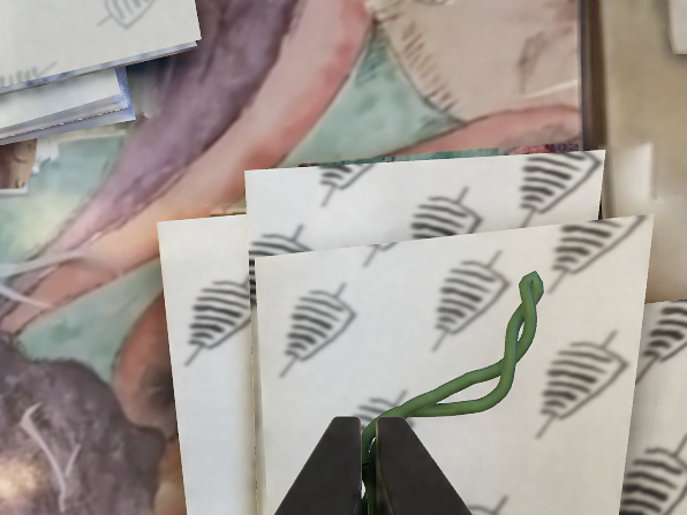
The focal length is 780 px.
What is the distance between the camera and the white printed paper at 225,474? Say it as you would aloud. two hundred twenty-three millimetres
So how far is the spot at pixel 368,396 from the white printed paper at 225,474? Say it as you would aloud. forty-seven millimetres
Where along the depth axis is the spot at pixel 512,221, counting from the camera? Say it as you would aloud. two hundred thirty-one millimetres
